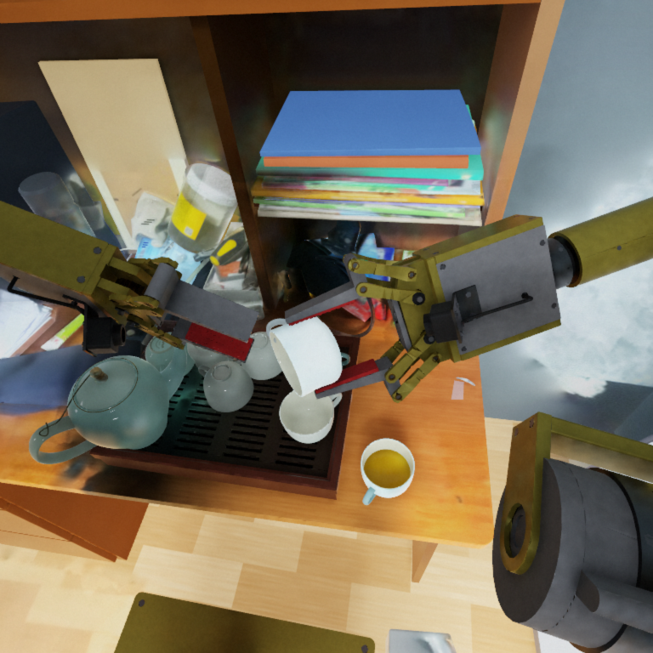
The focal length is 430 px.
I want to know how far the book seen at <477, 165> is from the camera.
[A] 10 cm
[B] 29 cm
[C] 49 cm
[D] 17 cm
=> [C]
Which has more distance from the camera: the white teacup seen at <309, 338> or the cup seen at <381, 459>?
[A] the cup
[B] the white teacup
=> [A]
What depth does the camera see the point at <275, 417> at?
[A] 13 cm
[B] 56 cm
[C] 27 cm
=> [B]
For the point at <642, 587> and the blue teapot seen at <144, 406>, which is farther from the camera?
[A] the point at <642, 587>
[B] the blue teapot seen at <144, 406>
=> [B]
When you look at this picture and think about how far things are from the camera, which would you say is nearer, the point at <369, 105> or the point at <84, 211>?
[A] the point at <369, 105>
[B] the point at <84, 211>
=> [A]
